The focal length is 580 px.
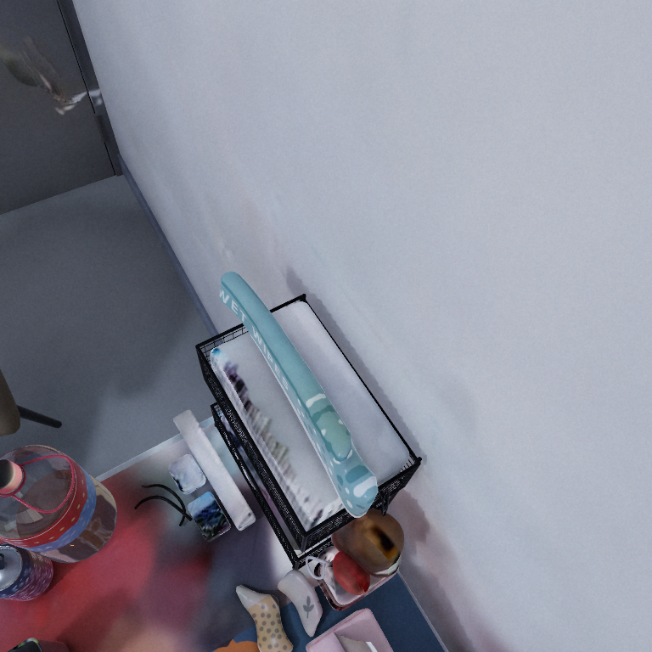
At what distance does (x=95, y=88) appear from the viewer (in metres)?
1.766

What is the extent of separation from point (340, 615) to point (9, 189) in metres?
1.743

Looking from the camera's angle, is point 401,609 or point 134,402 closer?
point 401,609

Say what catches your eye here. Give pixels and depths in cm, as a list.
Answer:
- brown rounded ornament (360, 549): 66.6 cm
- white curved container (300, 597): 81.3 cm
- dotted pouch (272, 620): 79.5 cm
- large drink bottle (58, 514): 63.9 cm
- teal packet (349, 474): 56.6 cm

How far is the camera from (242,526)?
0.823 meters

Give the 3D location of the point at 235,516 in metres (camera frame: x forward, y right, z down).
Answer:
(0.824, -0.129, 0.273)

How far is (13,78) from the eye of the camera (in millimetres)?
1614

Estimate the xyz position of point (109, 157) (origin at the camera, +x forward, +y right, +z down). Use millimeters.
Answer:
(2017, -756, -590)

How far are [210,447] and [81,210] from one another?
1456 millimetres

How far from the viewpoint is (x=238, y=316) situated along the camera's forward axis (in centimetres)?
68.7

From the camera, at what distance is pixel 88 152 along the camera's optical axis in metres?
1.946

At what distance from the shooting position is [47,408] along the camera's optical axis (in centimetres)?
167.1

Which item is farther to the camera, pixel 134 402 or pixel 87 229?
pixel 87 229

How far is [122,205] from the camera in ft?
6.677

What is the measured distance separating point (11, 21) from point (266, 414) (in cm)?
143.3

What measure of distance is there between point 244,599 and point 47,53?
1545 millimetres

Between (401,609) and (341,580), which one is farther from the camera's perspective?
(401,609)

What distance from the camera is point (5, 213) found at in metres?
1.976
